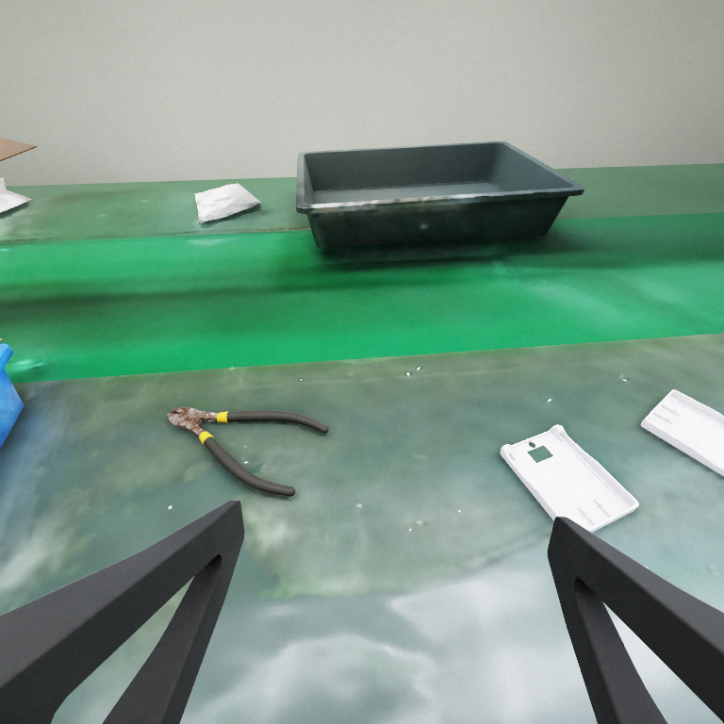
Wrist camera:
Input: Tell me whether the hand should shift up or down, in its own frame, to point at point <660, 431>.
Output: Down.
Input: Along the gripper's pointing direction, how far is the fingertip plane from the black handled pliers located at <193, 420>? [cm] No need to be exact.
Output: 21 cm.
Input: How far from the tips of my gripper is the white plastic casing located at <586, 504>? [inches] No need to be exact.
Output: 11 in.
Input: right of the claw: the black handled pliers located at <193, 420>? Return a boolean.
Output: False
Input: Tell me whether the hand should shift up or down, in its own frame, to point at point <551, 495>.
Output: Down.
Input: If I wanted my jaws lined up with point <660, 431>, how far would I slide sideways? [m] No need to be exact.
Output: 0.25 m right.
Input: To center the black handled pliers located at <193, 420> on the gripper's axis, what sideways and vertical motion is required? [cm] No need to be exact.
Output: 19 cm left, then 9 cm down.
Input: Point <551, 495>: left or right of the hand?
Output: Right.
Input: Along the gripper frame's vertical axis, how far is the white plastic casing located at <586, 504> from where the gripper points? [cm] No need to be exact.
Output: 13 cm down.
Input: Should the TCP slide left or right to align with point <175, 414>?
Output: Left.
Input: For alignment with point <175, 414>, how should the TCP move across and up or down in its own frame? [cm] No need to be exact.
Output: 21 cm left, then 9 cm down.
